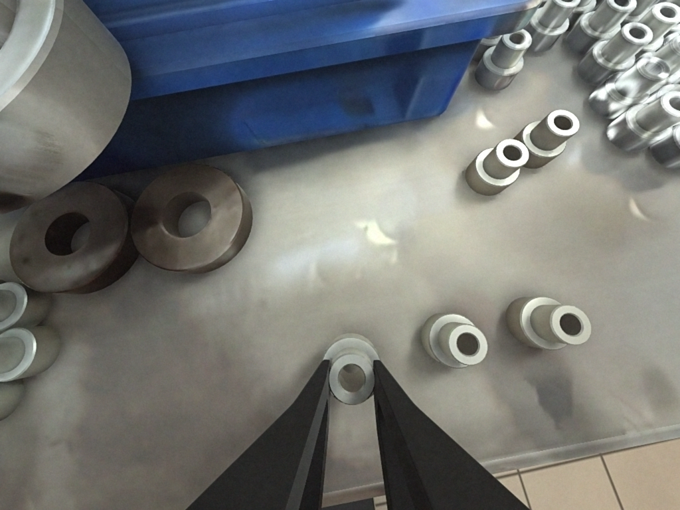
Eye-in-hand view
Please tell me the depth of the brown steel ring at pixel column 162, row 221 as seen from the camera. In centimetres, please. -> About 14.3 centimeters from the camera.
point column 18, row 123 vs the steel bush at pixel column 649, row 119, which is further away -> My answer is the steel bush at pixel column 649, row 119.
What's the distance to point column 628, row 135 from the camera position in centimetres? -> 15.4 centimeters, roughly.
